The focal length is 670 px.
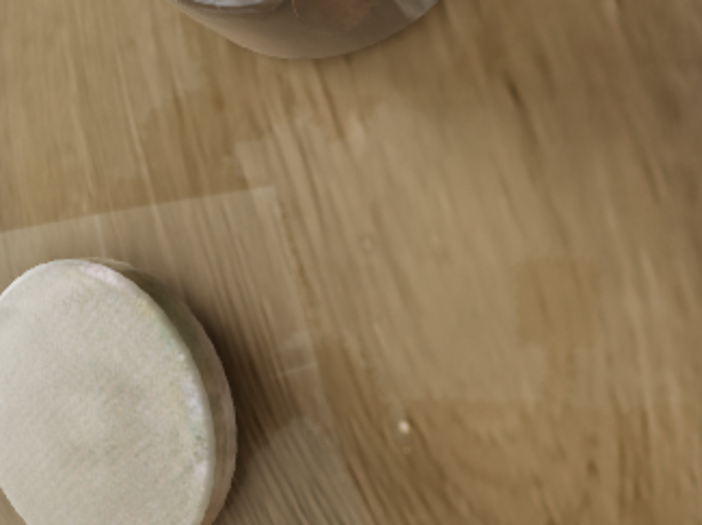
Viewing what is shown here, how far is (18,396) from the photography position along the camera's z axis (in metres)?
0.18

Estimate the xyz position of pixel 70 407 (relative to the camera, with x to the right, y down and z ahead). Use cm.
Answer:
(-8.0, 3.9, 17.6)

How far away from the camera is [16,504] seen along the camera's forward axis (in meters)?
0.18

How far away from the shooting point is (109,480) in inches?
6.81

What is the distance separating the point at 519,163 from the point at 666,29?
49 millimetres

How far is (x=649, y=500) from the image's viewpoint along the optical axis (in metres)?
0.14

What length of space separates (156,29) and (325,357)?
0.341 ft

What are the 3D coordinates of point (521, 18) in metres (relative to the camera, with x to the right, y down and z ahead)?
(0.040, -0.060, 0.153)

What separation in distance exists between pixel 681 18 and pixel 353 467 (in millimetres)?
139

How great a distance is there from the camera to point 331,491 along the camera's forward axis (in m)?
0.17

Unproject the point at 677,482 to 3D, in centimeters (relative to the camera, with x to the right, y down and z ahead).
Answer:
(7.7, 5.4, 14.3)

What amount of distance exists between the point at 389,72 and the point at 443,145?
0.02 meters

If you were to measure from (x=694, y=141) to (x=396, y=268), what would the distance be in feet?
0.26

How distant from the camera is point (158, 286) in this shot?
0.583 feet

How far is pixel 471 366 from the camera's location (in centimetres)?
15.7

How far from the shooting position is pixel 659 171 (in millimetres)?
144

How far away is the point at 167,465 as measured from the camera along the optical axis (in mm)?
167

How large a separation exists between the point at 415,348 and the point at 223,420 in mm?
53
